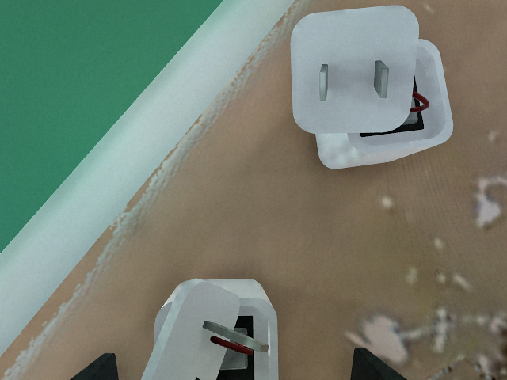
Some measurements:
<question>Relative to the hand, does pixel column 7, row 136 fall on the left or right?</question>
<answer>Left.</answer>
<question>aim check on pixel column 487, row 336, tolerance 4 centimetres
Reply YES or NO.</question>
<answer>NO.</answer>
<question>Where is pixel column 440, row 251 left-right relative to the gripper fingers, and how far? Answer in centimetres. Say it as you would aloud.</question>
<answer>Eight centimetres to the right.</answer>
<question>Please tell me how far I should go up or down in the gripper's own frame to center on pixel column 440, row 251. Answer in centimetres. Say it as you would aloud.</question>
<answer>Two centimetres up.</answer>
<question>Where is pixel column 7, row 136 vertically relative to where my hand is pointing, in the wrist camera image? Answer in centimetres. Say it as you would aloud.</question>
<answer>Six centimetres up.</answer>
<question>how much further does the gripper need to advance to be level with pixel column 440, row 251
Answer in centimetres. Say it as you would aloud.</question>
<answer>Three centimetres.</answer>
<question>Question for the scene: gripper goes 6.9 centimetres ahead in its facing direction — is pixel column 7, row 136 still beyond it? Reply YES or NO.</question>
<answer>NO.</answer>
